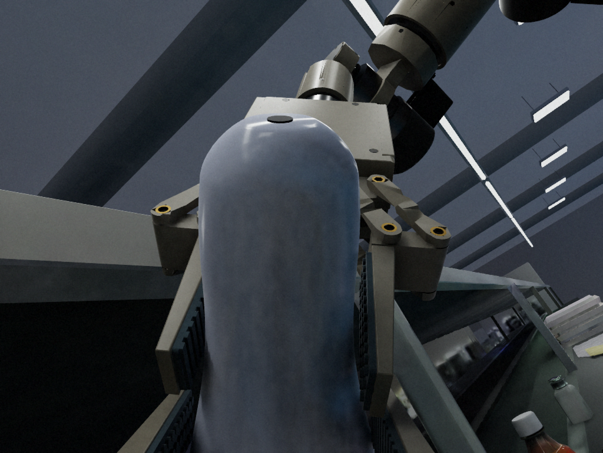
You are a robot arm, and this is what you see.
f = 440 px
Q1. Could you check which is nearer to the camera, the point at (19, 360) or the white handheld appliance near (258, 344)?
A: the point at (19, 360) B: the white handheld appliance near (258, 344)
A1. B

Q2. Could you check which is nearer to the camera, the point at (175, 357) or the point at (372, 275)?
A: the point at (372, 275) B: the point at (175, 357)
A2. B

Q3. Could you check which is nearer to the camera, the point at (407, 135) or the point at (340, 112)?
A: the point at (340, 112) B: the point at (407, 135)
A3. A

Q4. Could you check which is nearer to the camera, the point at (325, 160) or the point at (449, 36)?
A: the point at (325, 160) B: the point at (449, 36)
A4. A

